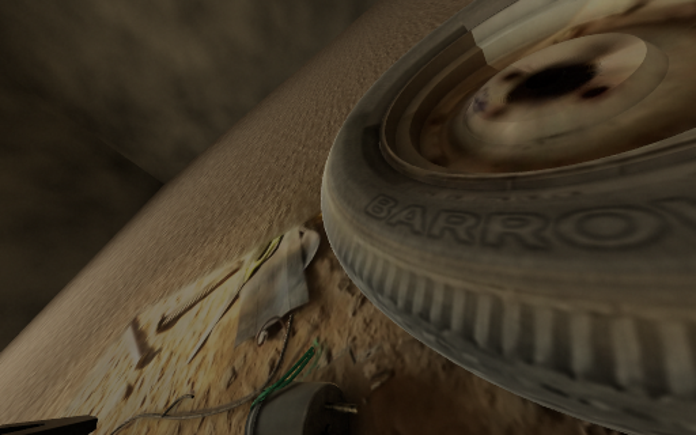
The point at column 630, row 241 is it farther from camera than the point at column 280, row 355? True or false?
False.

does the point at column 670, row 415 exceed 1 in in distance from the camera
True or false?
True.

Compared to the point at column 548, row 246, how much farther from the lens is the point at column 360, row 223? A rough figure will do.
Close to 3 in.

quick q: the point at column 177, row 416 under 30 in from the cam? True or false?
True.

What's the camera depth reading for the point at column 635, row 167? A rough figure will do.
I'd estimate 4 in.

